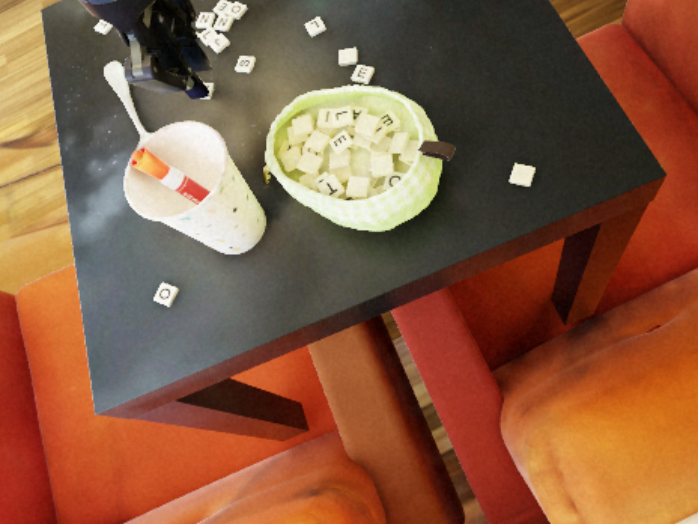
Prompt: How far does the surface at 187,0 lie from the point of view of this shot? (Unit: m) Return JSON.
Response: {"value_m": 0.56}

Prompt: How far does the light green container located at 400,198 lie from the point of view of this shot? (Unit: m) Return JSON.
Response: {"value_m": 0.45}

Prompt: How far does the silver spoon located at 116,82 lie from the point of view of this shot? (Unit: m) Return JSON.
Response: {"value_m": 0.66}

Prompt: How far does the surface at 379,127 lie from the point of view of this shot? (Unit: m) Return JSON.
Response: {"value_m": 0.50}

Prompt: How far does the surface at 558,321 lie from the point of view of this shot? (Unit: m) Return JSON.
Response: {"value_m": 0.87}

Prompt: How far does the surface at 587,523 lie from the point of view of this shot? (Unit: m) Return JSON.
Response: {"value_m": 0.43}

